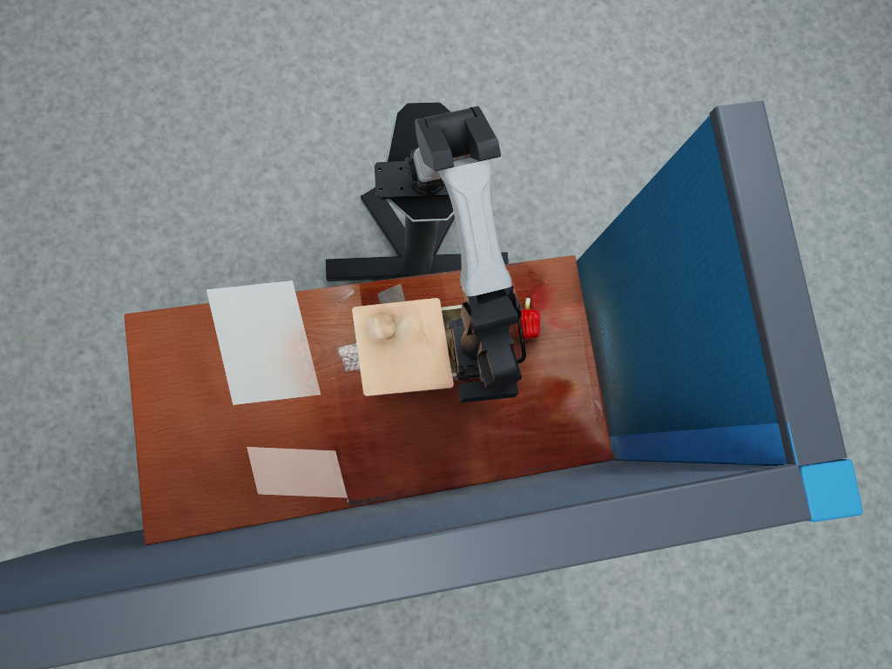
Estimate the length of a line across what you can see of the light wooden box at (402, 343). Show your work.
True size ≈ 15.8 cm
Endpoints: (397, 302), (408, 391)
Size in the image = sqrt((408 - 397)^2 + (391 - 302)^2) = 90 px
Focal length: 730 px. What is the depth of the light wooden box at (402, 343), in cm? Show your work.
Depth = focal length * true size / size in the image = 730 * 15.8 / 90 = 128.2 cm
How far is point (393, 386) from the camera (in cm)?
125.6
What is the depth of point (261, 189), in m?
2.206
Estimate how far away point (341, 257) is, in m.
2.187
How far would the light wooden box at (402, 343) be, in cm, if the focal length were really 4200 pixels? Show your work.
Depth = focal length * true size / size in the image = 4200 * 15.8 / 90 = 737.3 cm
